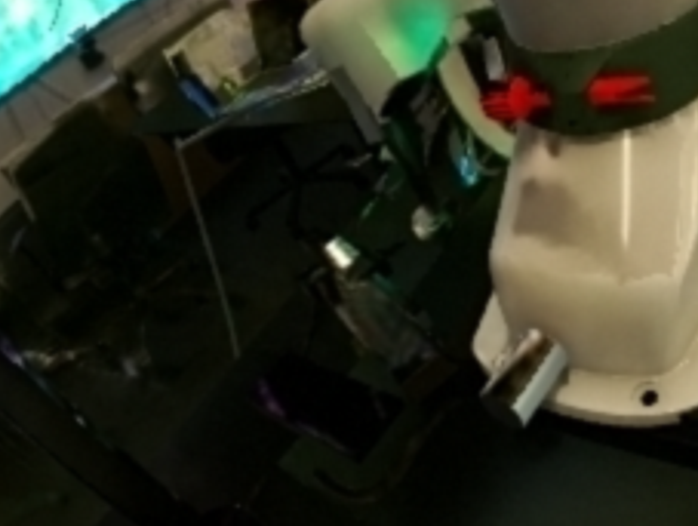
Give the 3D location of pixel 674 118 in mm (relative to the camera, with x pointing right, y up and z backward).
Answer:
(143, 60, -220)

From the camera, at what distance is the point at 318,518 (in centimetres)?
33.4

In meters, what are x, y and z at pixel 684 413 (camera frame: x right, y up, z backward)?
(0.148, -0.071, -0.223)

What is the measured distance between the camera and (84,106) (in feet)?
5.396

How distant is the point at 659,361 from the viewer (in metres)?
0.234

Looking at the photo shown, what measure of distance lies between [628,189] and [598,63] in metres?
0.055

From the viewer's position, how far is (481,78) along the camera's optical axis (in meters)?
0.478

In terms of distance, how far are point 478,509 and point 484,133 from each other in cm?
25.8

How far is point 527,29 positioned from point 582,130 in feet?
0.176

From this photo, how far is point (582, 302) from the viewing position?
23.9 cm

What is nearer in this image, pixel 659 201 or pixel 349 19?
pixel 659 201

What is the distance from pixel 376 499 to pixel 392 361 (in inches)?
3.35

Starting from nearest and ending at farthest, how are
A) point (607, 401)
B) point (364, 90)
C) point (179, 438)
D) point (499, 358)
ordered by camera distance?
point (607, 401), point (499, 358), point (364, 90), point (179, 438)

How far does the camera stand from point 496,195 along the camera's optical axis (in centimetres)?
47.1

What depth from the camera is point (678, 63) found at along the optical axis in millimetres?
209

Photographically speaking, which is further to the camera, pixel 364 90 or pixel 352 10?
pixel 364 90

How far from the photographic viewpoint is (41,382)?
9.52 inches

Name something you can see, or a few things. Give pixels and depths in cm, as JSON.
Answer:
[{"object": "white rounded shell", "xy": [388, 13], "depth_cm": 35.4}]
